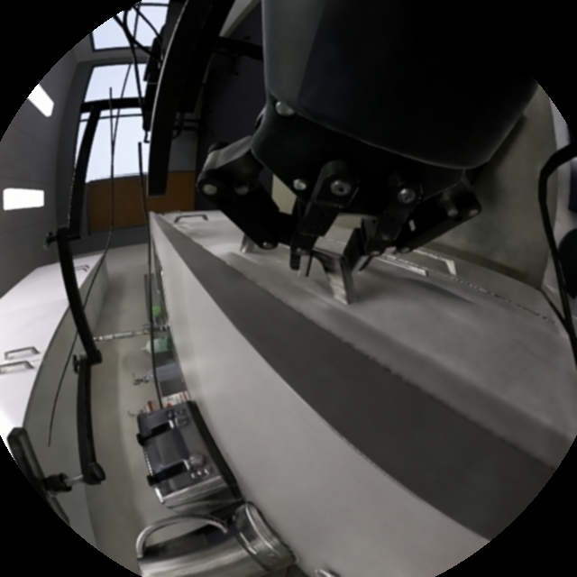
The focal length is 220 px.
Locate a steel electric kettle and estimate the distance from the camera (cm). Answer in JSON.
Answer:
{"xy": [245, 526], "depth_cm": 20.8}

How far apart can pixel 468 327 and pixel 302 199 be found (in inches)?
5.52

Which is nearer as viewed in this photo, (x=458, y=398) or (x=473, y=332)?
(x=458, y=398)

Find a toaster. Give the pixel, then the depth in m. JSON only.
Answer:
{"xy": [190, 485], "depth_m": 0.291}

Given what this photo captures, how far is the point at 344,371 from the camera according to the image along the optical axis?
3.24 inches

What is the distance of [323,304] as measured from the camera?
0.471 feet

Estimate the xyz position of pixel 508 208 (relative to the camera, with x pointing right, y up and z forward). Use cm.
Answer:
(79.0, 28.7, 48.6)

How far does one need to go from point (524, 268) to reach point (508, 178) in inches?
12.87

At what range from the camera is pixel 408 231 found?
11.4cm

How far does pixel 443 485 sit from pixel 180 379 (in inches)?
39.17

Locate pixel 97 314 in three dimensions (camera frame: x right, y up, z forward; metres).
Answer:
(-1.352, -0.182, 1.169)

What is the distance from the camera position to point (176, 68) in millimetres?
70

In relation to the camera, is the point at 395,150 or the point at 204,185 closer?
the point at 395,150

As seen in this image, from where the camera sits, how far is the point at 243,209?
89 millimetres

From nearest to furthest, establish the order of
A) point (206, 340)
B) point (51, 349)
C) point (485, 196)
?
point (206, 340), point (51, 349), point (485, 196)

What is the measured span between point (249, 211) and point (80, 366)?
1.455ft

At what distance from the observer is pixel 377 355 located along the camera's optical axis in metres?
0.095

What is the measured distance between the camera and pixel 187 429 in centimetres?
42.1

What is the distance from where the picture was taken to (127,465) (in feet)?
1.366

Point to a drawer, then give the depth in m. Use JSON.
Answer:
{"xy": [500, 289], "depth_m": 0.320}
